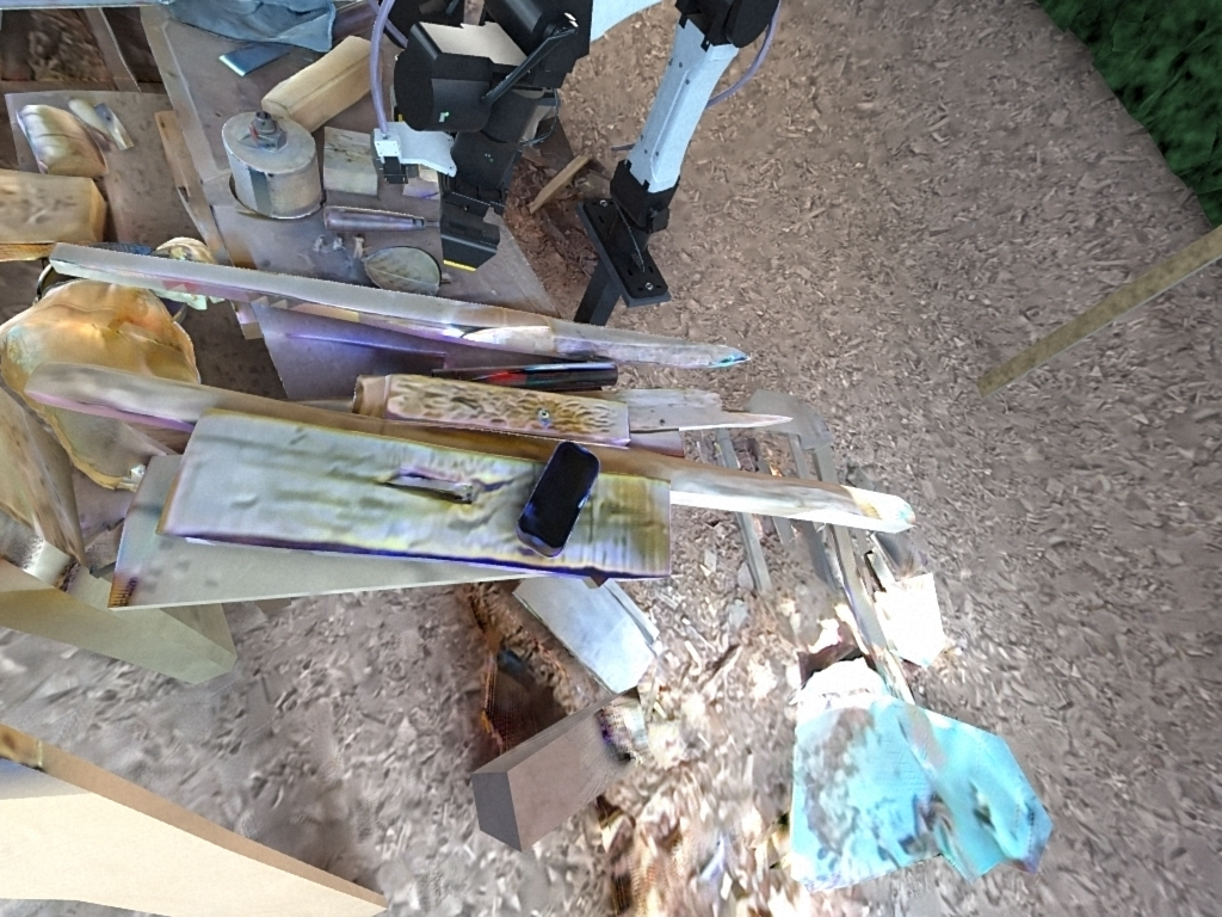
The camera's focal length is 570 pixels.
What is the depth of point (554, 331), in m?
0.782
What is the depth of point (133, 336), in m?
0.651
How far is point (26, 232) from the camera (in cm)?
69.8
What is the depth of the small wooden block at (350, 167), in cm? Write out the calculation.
Actual size ≈ 9.1 cm
Endpoints: (350, 130), (350, 192)
Size in pixels = 192 - 130 = 62 px
Depth = focal length * actual size / size in pixels = 570 * 9.1 / 62 = 83.7 cm
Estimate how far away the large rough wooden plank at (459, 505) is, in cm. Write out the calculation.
Actual size ≈ 45.3 cm
Endpoints: (176, 472), (670, 530)
Size in pixels = sqrt((670 - 176)^2 + (530 - 472)^2) = 497 px
Depth = focal length * actual size / size in pixels = 570 * 45.3 / 497 = 52.0 cm
